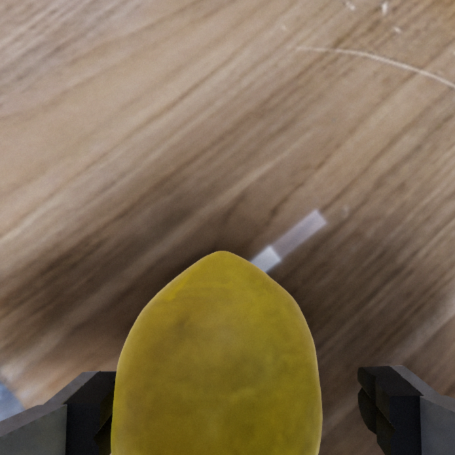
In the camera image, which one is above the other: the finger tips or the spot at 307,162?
the spot at 307,162
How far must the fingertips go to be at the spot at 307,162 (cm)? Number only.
9.3
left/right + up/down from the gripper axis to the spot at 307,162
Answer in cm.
2.8 right, 8.6 up
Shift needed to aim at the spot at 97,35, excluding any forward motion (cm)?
6.7 left, 14.3 up
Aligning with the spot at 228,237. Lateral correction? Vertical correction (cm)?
0.8 left, 5.2 up
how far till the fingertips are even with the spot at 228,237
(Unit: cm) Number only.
2.1
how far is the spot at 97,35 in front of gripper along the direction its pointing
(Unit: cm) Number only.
1.9
